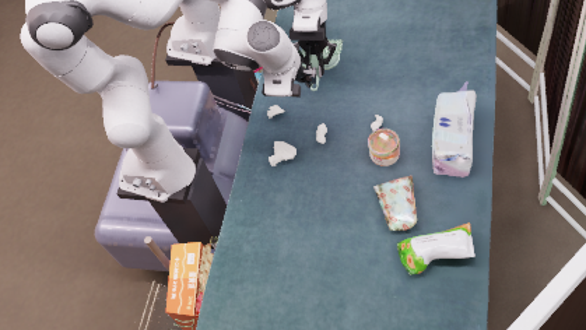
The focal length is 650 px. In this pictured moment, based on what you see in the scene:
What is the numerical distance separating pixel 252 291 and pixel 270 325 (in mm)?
104

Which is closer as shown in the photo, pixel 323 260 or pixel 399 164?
pixel 323 260

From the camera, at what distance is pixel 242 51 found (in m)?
1.448

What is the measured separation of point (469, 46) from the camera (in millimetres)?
1964

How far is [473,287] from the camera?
155.6cm

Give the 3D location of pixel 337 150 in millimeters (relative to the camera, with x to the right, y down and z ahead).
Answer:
(127, -41, 1841)

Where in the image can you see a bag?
[413,252]

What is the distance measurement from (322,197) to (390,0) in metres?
0.753

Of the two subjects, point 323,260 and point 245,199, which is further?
point 245,199

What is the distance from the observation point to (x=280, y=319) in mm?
1596

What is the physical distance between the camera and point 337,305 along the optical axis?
1.590 metres

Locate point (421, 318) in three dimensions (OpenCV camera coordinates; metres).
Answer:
(0.309, 0.367, 1.537)

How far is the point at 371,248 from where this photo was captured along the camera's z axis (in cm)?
165.9

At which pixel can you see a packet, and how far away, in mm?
(400,214), 1655 mm

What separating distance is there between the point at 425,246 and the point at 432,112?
454 millimetres

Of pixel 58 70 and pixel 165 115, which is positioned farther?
pixel 165 115

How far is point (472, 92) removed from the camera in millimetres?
1736

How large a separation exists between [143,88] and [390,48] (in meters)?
0.808

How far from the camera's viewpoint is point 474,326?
4.934 ft
